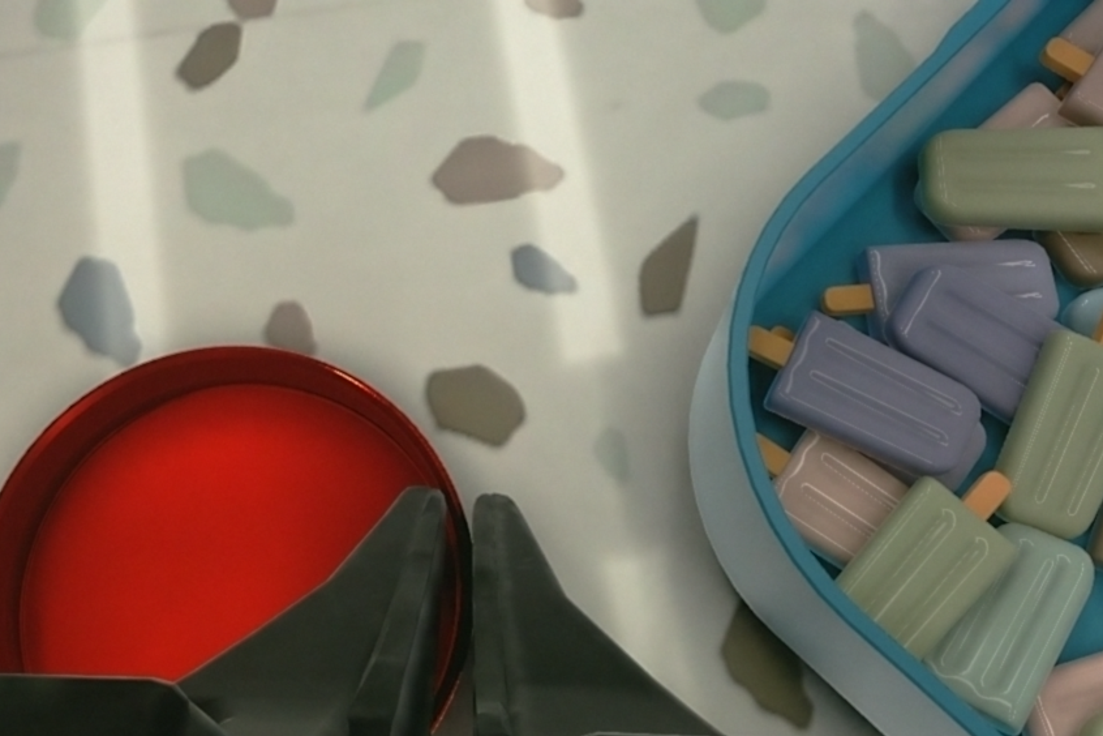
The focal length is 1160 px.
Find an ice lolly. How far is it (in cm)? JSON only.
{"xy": [895, 402], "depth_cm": 16.3}
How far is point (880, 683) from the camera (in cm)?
13.6
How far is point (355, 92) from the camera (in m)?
0.19
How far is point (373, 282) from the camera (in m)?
0.18
